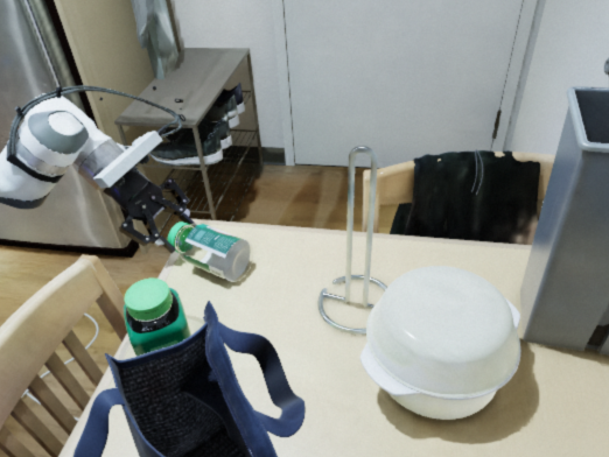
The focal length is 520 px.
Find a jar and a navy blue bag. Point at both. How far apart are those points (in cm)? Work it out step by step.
Jar: at (225, 258), depth ≈ 90.4 cm
Navy blue bag: at (196, 382), depth ≈ 59.5 cm
Offset across the image ≈ 14.4 cm
Depth offset = 90.4 − 59.5 = 30.9 cm
Distance = √(offset across the image² + depth offset²) = √(14.4² + 30.9²) = 34.1 cm
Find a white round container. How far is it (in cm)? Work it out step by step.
Pixel: (455, 350)
Edge pixels: (366, 331), (516, 331)
Size in the image = 516 − 366 = 150 px
True size ≈ 19.2 cm
Depth = focal length × true size / size in the image = 520 × 19.2 / 150 = 66.6 cm
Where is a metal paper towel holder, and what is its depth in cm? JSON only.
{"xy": [370, 154], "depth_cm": 67.7}
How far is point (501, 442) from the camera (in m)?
0.690
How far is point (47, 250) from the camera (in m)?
2.335
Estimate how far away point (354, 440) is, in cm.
70.9
